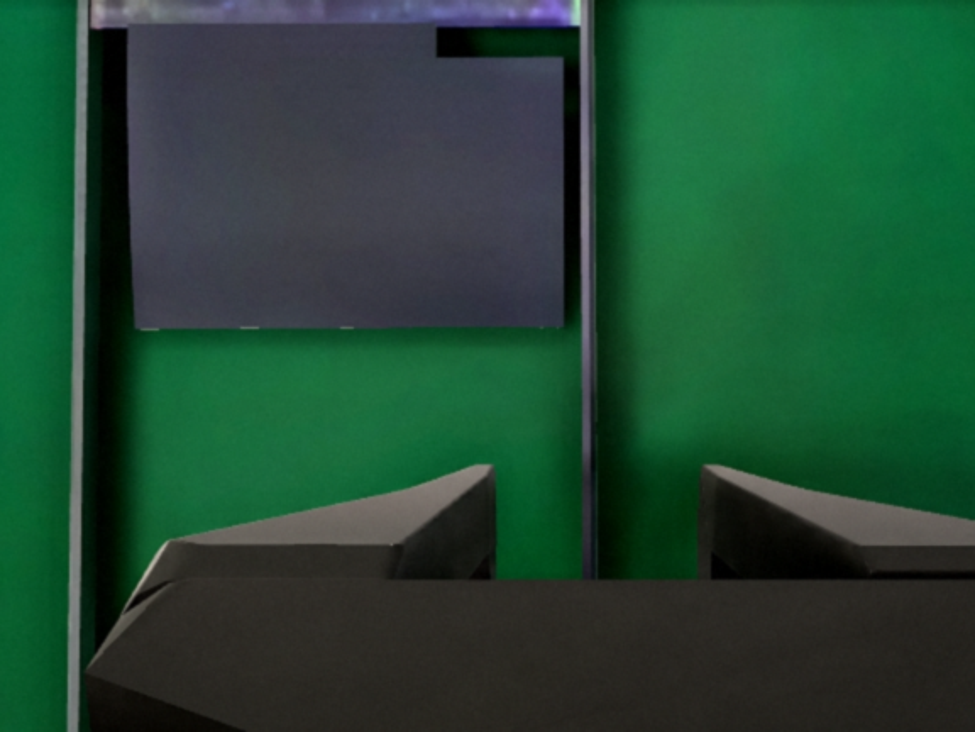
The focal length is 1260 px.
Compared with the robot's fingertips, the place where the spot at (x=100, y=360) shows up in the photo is higher.
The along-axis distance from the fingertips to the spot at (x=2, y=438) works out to 0.022 meters.
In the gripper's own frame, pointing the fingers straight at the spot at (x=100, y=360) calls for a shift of 0.075 meters to the left and 0.011 meters up.
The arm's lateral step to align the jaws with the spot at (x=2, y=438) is 0.089 meters to the left.
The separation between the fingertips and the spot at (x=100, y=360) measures 0.080 meters.
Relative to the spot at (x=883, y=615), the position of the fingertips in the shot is higher.
